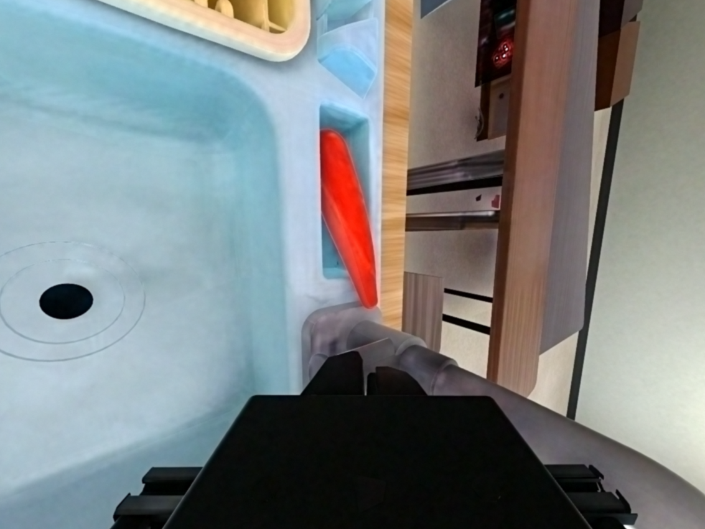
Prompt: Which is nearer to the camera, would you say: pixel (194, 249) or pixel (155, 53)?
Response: Pixel (155, 53)

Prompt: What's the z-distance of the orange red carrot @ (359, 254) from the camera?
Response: 15.7 cm

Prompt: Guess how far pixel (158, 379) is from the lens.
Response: 16.7 cm

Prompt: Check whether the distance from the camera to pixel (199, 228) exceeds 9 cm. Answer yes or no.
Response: Yes

